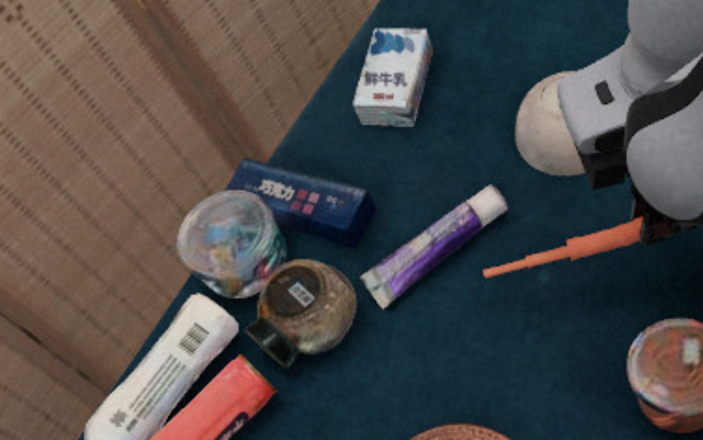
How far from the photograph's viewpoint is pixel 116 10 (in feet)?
5.20

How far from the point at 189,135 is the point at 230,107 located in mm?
100

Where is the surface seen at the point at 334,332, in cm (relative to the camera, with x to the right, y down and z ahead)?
(-1.6, 11.2, 96.4)

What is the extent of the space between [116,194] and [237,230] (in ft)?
2.41

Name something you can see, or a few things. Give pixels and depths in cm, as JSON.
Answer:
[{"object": "red cylindrical can", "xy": [192, 437], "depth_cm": 93.7}, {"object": "purple toothpaste tube", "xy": [401, 276], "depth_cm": 100.4}, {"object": "jar", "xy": [325, 293], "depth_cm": 96.1}]

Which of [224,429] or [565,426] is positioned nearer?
[565,426]

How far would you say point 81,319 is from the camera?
1.76m

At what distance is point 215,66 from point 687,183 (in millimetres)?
1314

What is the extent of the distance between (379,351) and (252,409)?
0.14 metres

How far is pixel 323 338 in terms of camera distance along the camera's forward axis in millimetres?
960

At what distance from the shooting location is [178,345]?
991mm

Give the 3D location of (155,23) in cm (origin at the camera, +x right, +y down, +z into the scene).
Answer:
(-31.8, -31.9, 165.2)

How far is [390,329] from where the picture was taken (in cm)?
99.4

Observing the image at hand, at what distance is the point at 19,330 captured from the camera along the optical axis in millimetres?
1648

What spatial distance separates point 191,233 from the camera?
1.06 metres

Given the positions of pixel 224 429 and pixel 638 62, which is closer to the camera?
pixel 638 62

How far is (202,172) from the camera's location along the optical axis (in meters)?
1.87

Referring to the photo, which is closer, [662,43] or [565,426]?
[662,43]
